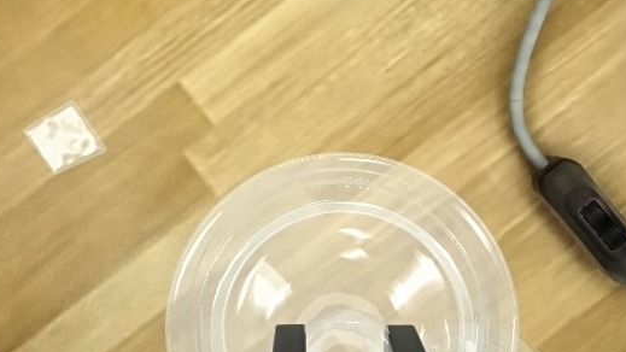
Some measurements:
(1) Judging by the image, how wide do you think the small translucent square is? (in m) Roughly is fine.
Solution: 0.03 m.
